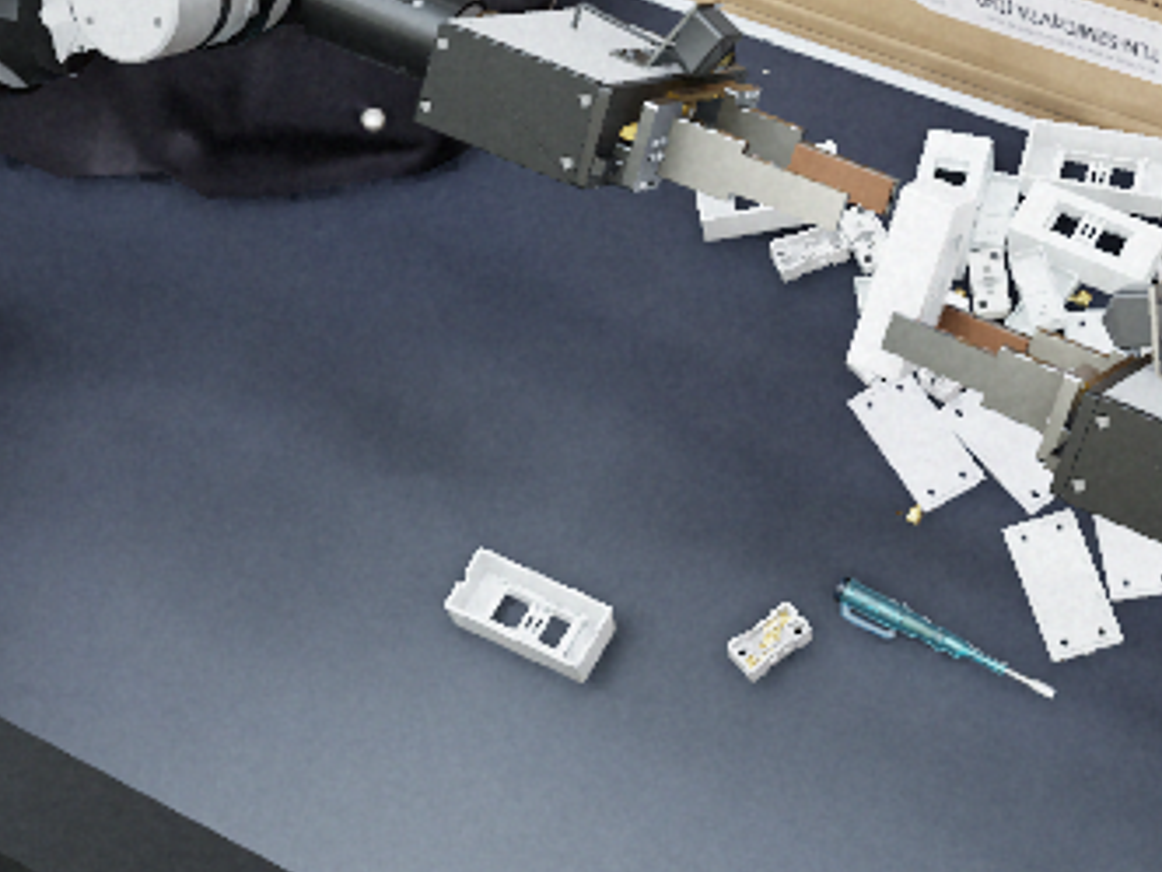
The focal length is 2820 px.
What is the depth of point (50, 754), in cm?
74.0
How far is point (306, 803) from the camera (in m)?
1.402
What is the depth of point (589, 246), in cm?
154.3
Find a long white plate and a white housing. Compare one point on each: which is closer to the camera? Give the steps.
Long white plate: pixel (1062, 597), depth ≈ 140.3 cm
White housing: pixel (901, 278), depth ≈ 113.7 cm
Comparison: 113.7 < 140.3
Closer: white housing
